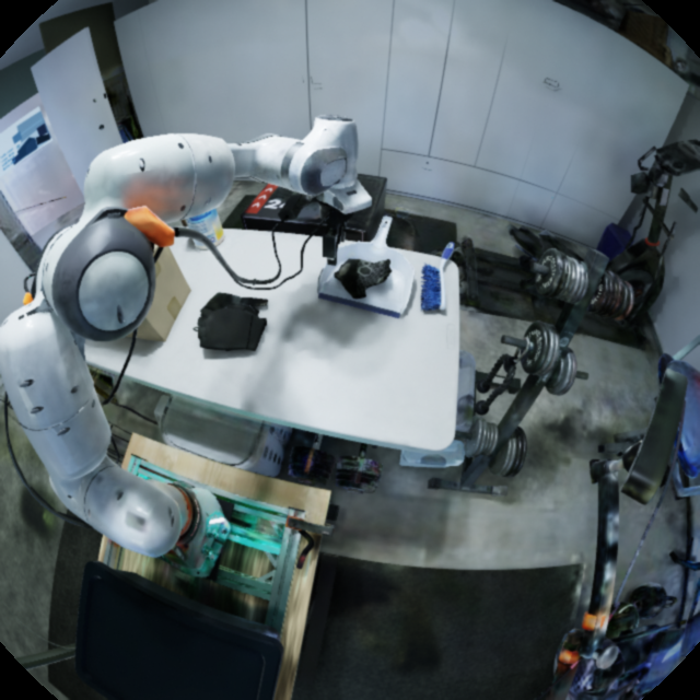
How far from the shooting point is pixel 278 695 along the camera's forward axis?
1.347ft

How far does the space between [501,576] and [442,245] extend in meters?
2.211

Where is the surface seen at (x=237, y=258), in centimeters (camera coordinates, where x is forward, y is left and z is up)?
(91.4, 35.2, 28.6)

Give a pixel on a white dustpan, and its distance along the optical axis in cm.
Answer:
[386, 292], 84.5 cm

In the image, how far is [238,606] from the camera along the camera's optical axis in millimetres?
542

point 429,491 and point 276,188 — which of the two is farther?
point 276,188

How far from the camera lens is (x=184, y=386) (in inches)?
27.19

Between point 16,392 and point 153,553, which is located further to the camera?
point 153,553

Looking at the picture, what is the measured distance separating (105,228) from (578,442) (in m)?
2.125

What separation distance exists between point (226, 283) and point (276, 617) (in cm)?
89.2

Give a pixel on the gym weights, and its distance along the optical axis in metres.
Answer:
(534, 362), 0.814 metres

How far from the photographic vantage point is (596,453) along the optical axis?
4.694ft

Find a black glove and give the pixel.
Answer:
(225, 329)

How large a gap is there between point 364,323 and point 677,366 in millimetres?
1538

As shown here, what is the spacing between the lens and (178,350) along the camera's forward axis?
74.1cm

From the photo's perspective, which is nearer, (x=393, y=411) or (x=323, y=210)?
(x=323, y=210)

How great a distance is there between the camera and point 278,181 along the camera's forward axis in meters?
0.483

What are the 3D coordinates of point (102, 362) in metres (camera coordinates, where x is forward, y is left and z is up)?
(0.713, 0.719, -0.037)

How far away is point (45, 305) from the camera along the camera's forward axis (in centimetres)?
20.1

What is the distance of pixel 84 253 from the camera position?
0.175 metres
